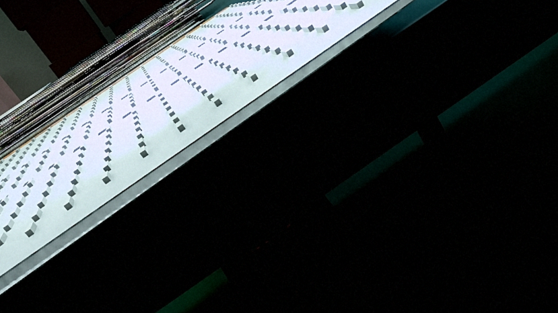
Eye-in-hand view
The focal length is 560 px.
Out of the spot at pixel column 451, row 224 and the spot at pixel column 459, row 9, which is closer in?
the spot at pixel column 459, row 9
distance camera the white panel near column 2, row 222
15.2 cm
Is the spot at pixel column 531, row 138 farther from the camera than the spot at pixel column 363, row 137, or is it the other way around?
the spot at pixel column 531, row 138
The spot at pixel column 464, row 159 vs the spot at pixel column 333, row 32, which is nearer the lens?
the spot at pixel column 333, row 32
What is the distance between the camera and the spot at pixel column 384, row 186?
164.1 cm
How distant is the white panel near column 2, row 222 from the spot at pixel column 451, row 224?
127.2 cm
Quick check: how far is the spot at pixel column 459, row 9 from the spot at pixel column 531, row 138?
141.5 cm
